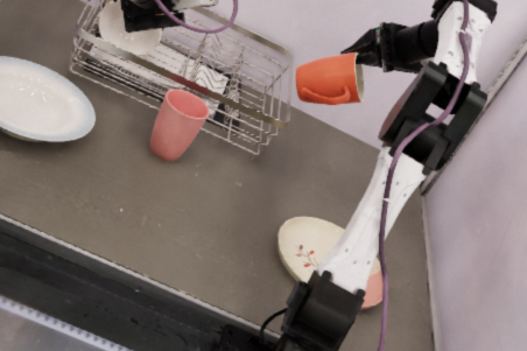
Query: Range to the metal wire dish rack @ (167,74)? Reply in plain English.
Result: I'd say 1.48 m.
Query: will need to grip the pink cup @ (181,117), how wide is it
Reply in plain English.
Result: That'd be about 0.07 m.
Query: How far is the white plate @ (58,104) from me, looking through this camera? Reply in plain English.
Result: Somewhere near 1.41 m.
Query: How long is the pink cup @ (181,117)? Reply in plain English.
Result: Looks like 0.12 m.
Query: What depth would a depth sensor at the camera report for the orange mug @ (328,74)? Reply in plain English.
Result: About 1.41 m.
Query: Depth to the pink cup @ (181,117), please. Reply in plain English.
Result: Around 1.41 m.
